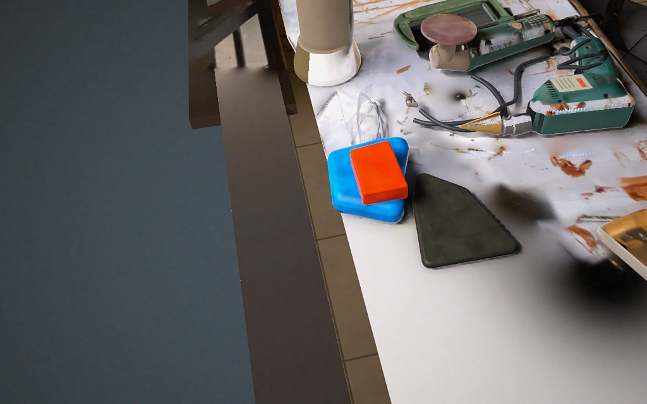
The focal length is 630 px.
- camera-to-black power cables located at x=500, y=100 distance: 109.5 centimeters.
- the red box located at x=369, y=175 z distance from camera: 94.1 centimeters.
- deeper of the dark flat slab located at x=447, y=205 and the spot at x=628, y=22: The spot at x=628, y=22.
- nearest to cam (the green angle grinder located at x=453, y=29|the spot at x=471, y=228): The spot at x=471, y=228.
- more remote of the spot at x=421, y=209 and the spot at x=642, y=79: The spot at x=642, y=79.
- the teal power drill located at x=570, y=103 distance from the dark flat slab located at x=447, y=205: 26.6 centimeters.
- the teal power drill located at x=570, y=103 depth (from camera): 100.5 centimeters.
